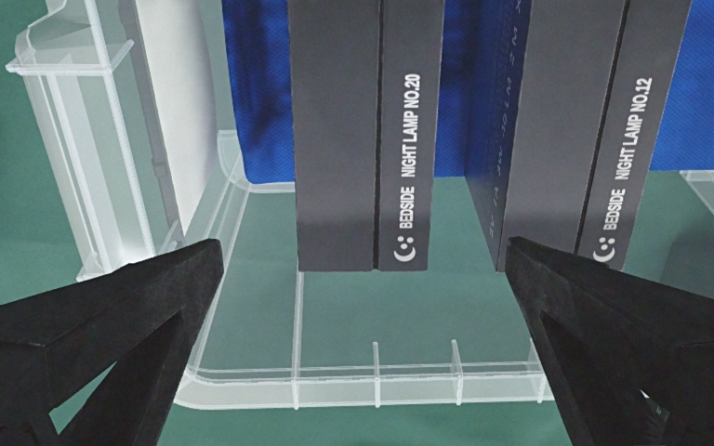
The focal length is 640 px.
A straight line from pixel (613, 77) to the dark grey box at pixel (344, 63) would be 92 mm long.
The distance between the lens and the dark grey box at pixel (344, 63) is 216 mm.
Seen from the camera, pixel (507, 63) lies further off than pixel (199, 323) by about 82 mm.
